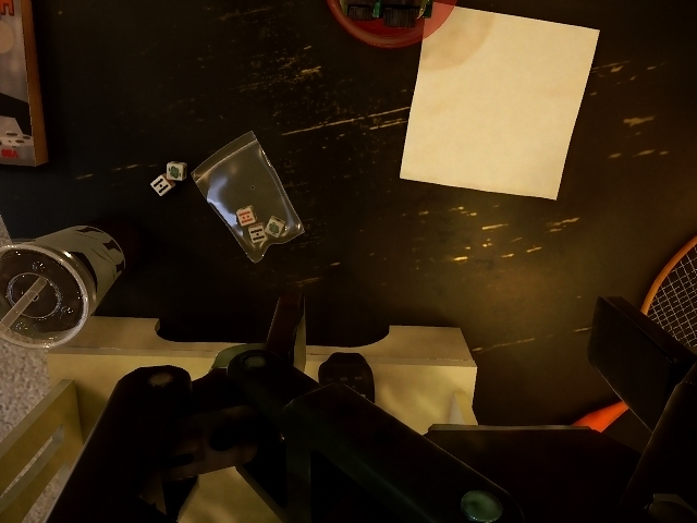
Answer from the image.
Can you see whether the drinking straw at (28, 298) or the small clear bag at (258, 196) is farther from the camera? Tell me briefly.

Probably the small clear bag.

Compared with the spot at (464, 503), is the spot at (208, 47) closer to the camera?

No

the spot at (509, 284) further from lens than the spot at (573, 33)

Yes

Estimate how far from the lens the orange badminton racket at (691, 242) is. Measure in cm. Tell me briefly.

56.2 cm or so.

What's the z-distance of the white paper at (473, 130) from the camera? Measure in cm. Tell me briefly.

52.8 cm.

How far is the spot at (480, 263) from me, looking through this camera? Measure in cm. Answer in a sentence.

Its depth is about 57.5 cm.

